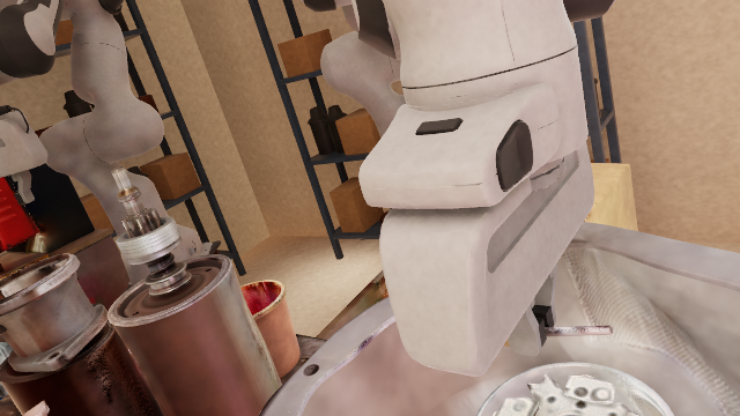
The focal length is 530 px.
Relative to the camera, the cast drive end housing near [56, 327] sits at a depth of 22.7 inches.
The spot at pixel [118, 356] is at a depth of 24.6 inches.
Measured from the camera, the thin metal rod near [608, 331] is 11.4 inches away.
